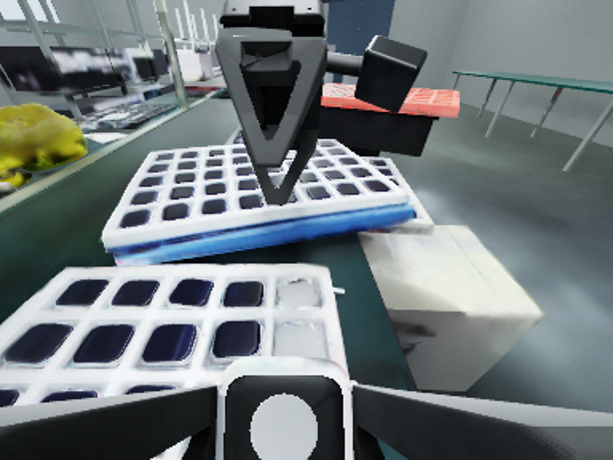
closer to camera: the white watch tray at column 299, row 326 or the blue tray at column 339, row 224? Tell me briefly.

Should be the white watch tray.

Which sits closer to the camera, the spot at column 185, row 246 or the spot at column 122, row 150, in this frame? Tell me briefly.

Pretty sure it's the spot at column 185, row 246.

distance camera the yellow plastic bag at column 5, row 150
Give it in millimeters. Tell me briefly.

Its depth is about 550 mm.

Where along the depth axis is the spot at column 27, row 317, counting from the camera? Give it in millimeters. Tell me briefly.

About 221 mm.

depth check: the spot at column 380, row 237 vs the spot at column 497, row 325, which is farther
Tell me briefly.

It would be the spot at column 380, row 237.

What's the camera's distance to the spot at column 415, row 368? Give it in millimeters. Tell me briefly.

823 mm, roughly.

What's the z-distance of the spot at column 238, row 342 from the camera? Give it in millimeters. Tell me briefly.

I'd estimate 218 mm.

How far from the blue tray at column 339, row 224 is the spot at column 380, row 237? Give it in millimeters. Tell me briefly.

Around 525 mm.

